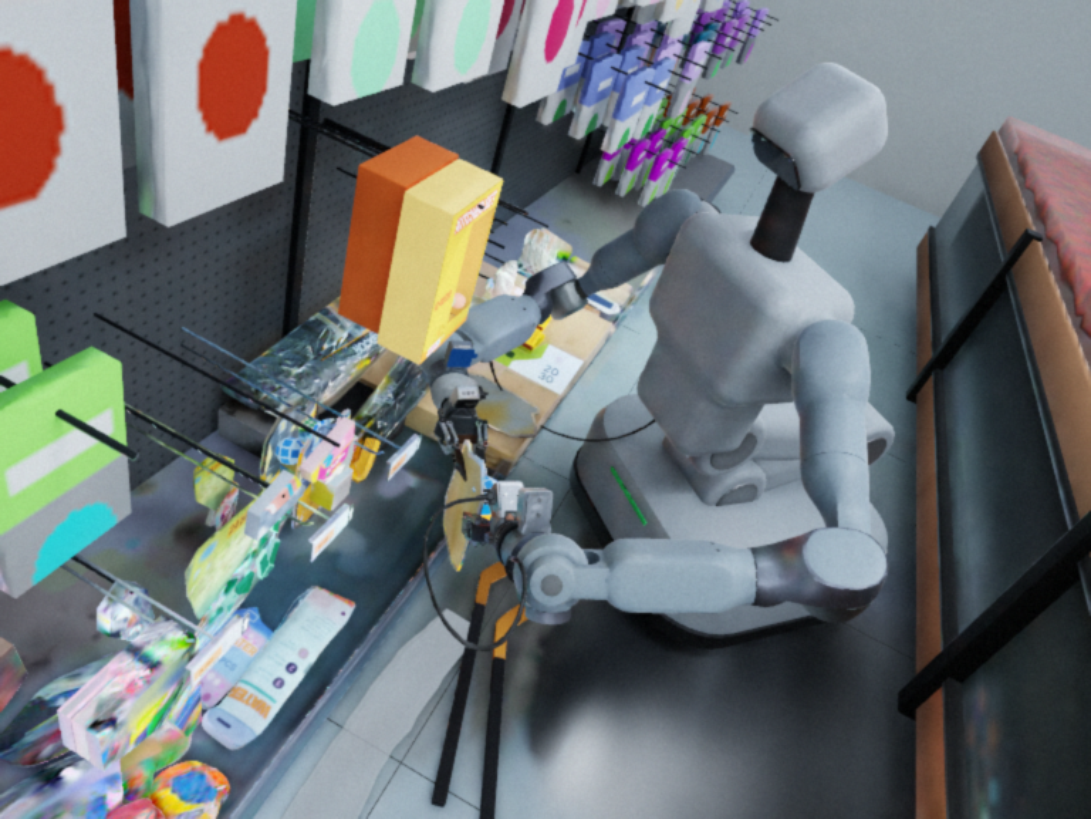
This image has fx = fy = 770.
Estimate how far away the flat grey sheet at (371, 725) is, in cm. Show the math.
True size ≈ 9.4 cm
Edge pixels: (352, 712), (398, 743)
Size in pixels = √((398 − 352)² + (743 − 712)²) = 55 px
Distance = focal length × true size / size in pixels = 770 × 9.4 / 55 = 131.6 cm
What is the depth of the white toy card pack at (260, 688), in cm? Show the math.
True size ≈ 27.7 cm
Edge pixels: (218, 741), (336, 594)
Size in pixels = √((336 − 218)² + (741 − 594)²) = 189 px
Distance = focal length × true size / size in pixels = 770 × 27.7 / 189 = 112.9 cm
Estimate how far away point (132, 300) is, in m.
1.112
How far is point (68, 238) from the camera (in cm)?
53.9
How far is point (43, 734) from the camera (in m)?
0.985
